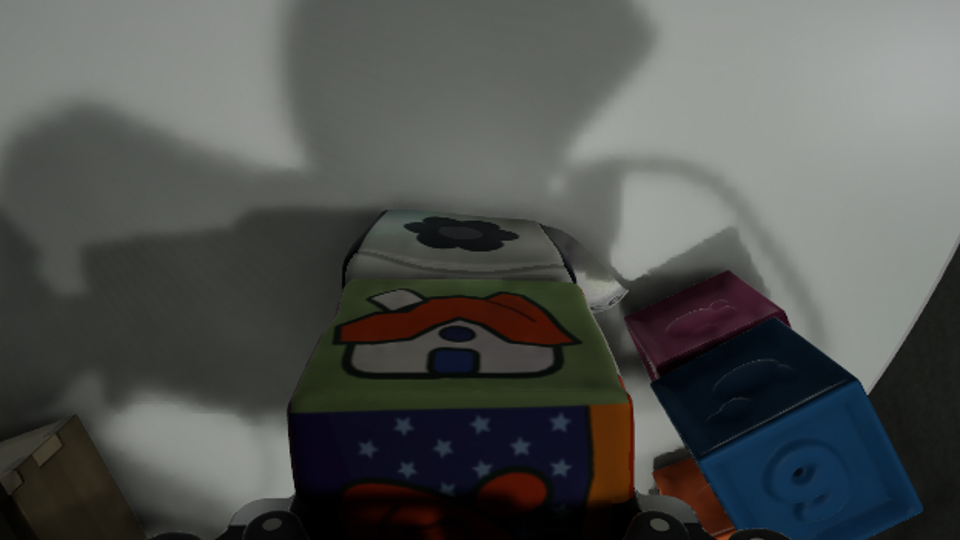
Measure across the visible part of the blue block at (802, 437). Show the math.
Actual size ~ 5.5 cm
Endpoints: (710, 487), (870, 401)
Size in pixels = sqrt((870 - 710)**2 + (487 - 401)**2) = 182 px
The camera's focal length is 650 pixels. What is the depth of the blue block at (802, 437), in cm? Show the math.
Depth = focal length * actual size / size in pixels = 650 * 5.5 / 182 = 19.6 cm
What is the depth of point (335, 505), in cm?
14.8
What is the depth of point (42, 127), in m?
0.283
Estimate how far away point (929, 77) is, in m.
0.280
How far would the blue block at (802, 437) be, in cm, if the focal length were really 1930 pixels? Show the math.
Depth = focal length * actual size / size in pixels = 1930 * 5.5 / 182 = 58.3 cm
